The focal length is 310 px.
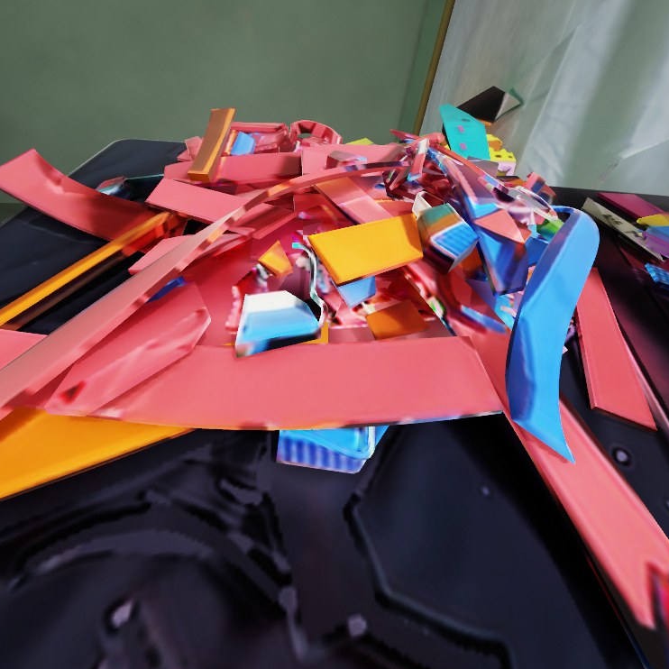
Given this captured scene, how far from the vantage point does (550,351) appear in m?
0.093

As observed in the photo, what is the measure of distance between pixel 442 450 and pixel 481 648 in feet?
0.149

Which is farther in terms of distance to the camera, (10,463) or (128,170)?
(128,170)

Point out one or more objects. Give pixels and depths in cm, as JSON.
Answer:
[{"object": "yellow rectangular snippet", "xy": [374, 245], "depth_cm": 12.9}, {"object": "long pink band", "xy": [44, 360], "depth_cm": 8.2}, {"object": "multicoloured scrap", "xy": [445, 239], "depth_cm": 12.4}]

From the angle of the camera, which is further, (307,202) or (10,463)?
(307,202)

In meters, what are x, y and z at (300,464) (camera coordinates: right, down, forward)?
(-0.010, 0.037, 0.090)

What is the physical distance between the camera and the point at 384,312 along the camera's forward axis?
0.389ft

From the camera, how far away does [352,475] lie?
0.094 meters

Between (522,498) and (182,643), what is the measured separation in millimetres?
94

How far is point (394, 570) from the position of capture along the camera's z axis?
0.260 ft

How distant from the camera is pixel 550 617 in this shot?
3.02 inches

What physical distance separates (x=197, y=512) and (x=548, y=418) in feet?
0.322

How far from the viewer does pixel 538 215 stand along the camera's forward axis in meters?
0.158

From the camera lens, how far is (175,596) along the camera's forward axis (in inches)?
2.81

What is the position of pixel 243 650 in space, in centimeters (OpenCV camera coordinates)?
(-1.9, 6.7, 6.7)

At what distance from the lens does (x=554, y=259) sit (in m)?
0.118

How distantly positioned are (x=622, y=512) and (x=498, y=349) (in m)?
0.052
